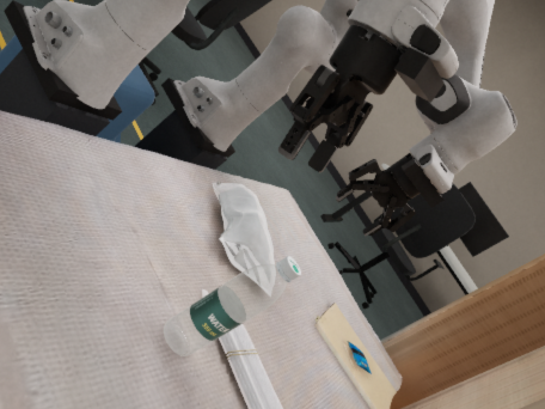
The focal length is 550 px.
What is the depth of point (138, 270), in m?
0.85
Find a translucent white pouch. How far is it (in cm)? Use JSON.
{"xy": [247, 239], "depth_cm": 109.7}
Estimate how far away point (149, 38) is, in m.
0.92
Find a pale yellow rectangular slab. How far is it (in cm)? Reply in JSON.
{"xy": [374, 386], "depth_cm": 136.6}
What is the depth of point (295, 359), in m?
1.12
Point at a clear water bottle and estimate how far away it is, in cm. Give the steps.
Pixel: (259, 284)
Opposite edges: (214, 289), (238, 326)
Size in the image = √((238 − 214)² + (326 − 289)²) = 44 px
Physical size ≈ 6.1 cm
Depth = focal length × physical size / size in the image = 550 × 6.1 / 44 = 76.2 cm
